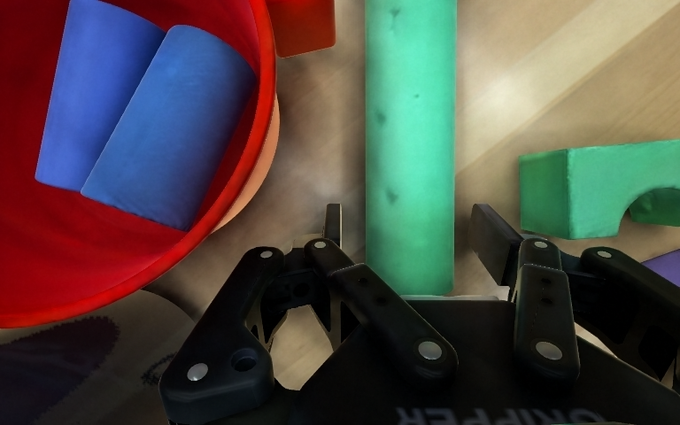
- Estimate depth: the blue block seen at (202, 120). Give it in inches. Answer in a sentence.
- The blue block seen at (202, 120) lies at roughly 5.0 inches from the camera.
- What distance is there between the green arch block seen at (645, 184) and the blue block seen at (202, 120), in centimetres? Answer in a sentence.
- Going straight from the green arch block seen at (645, 184) to the blue block seen at (202, 120) covers 17.7 centimetres.
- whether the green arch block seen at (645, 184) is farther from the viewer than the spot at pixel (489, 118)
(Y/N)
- N
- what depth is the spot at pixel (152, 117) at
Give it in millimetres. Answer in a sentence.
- The depth of the spot at pixel (152, 117) is 120 millimetres.
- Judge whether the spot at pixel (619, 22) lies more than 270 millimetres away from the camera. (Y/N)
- N
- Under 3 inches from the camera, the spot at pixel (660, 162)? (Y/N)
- N
